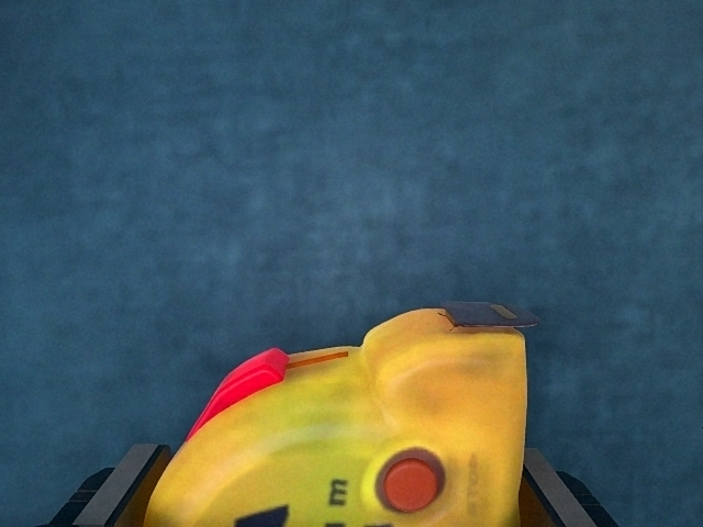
the spot at pixel (436, 518) distance to camera = 11.3 cm.
the spot at pixel (120, 502) depth (from camera) = 11.6 cm.
depth at the spot at pixel (97, 509) = 11.3 cm.
spatial distance the spot at pixel (436, 518) to the spot at pixel (467, 458) = 1.1 cm.
the spot at pixel (97, 509)–the spot at pixel (120, 502) distance = 0.4 cm.
the spot at pixel (428, 380) / the spot at pixel (419, 396) distance = 0.3 cm.
estimated depth of the spot at pixel (428, 380) = 11.2 cm.
